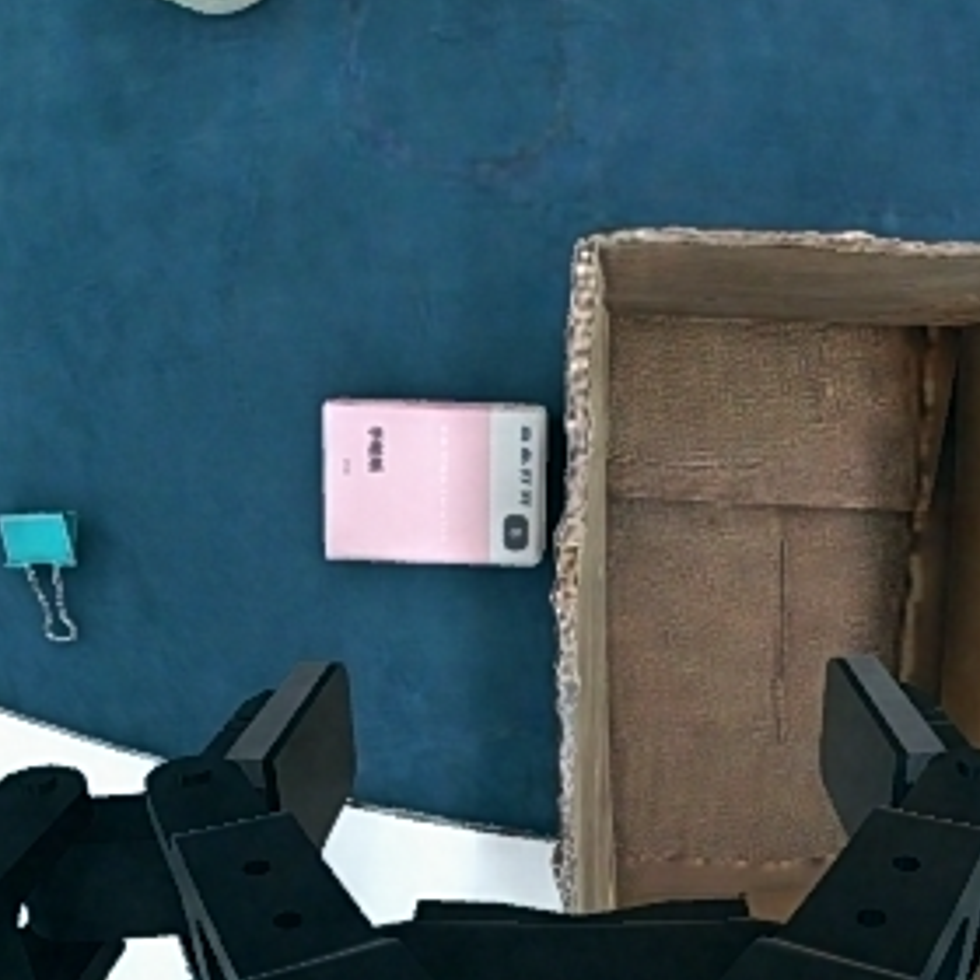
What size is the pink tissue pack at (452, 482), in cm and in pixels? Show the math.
Physical size ~ 7.3 cm
Edge pixels: (325, 478), (545, 485)
Size in the image = sqrt((545 - 325)**2 + (485 - 478)**2) = 220 px
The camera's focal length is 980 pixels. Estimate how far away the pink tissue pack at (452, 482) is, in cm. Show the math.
Distance from the camera = focal length * physical size / size in the image = 980 * 7.3 / 220 = 32.5 cm
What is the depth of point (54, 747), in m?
0.355
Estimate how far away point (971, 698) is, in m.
0.302
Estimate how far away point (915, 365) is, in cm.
32.0
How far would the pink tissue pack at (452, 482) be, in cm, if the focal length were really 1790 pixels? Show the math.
Distance from the camera = focal length * physical size / size in the image = 1790 * 7.3 / 220 = 59.4 cm
